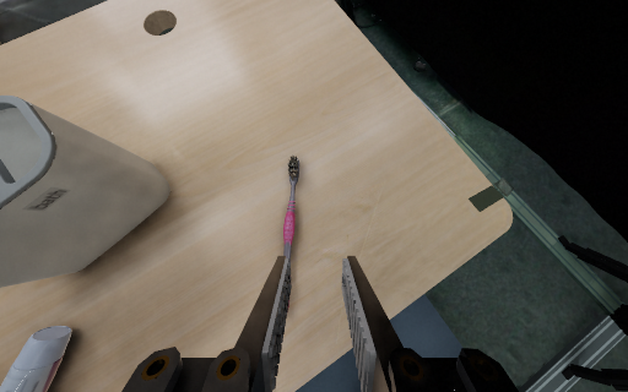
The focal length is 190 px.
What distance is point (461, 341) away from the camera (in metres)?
0.724

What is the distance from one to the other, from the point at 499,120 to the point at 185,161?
50.51 inches

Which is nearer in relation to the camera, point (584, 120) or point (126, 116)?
point (126, 116)

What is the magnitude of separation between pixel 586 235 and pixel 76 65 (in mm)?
1662

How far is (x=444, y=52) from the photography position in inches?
35.79

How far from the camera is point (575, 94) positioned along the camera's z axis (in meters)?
0.714

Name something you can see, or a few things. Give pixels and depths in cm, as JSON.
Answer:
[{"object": "pink toothbrush", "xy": [287, 226], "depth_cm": 21.1}]

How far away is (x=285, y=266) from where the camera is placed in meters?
0.104

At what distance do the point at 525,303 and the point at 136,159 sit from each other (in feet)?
4.192

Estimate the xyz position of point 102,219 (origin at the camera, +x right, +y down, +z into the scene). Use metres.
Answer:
(-0.202, 0.023, 0.177)

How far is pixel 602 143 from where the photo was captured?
0.726 metres

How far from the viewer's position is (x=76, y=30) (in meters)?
0.280

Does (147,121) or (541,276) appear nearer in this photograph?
(147,121)

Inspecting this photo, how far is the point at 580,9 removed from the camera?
0.628 metres

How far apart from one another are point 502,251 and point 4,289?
1.296 meters

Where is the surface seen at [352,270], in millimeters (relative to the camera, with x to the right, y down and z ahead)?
(21, 40, 100)

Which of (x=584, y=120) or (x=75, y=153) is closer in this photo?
(x=75, y=153)

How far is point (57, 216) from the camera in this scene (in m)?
0.144
